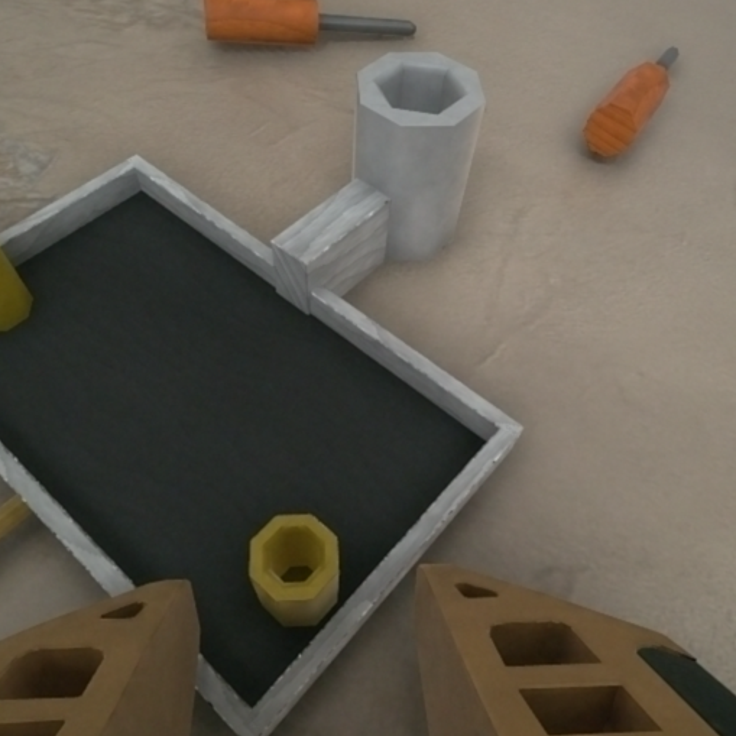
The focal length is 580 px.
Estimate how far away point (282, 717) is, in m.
0.109
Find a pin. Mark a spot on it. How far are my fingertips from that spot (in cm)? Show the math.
Where the fingertips would meet: pixel (301, 599), depth ≈ 9.6 cm
Pin: pixel (255, 7), depth ≈ 20.5 cm
Forward = object depth − fingertip depth = 20.5 − 9.6 = 10.9 cm
Right of the fingertips ≈ -2.5 cm
Down from the fingertips ≈ -17.7 cm
Total distance = √(forward² + right² + down²) = √(10.9² + (-2.5)² + (-17.7)²) = 20.9 cm
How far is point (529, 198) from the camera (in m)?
0.184
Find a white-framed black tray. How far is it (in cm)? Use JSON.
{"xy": [246, 381], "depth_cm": 14.2}
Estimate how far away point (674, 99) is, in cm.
21.3
